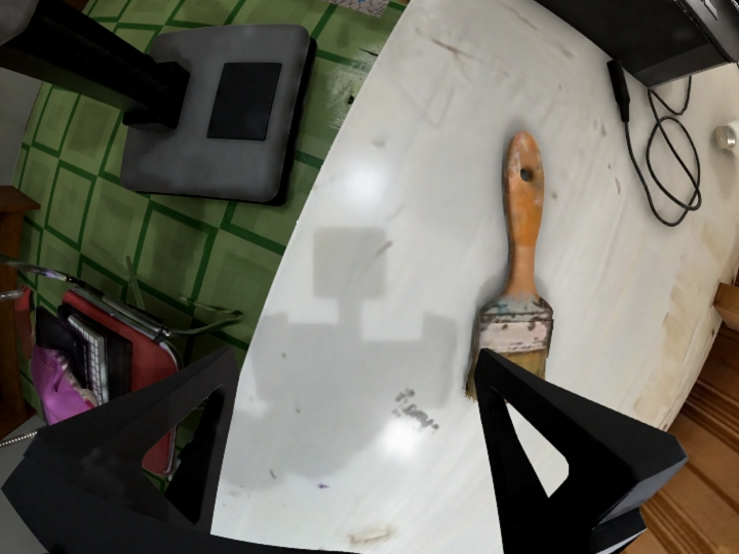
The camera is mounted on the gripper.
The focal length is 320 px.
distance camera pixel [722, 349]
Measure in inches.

9.6 inches.

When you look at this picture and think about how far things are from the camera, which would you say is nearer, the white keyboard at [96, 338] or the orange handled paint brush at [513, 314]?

The orange handled paint brush.

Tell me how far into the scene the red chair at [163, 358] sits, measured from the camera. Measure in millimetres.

521 millimetres.

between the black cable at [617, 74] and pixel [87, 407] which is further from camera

Pixel [87, 407].

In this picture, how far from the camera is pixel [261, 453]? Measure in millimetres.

243 millimetres.

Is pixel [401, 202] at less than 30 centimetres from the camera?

Yes.

